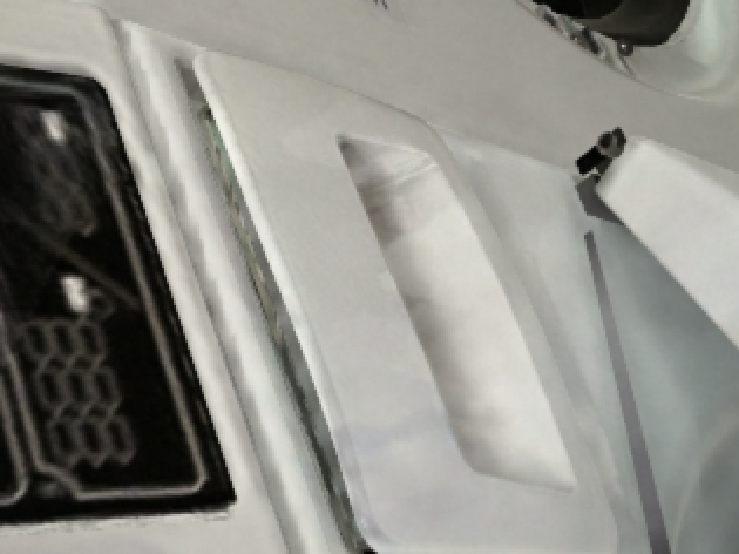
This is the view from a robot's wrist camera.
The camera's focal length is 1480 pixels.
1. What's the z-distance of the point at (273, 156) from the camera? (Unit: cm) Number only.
35.5
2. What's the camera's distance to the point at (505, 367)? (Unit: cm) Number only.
38.3
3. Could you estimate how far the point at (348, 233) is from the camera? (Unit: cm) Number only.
35.5
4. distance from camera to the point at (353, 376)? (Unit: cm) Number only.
32.3
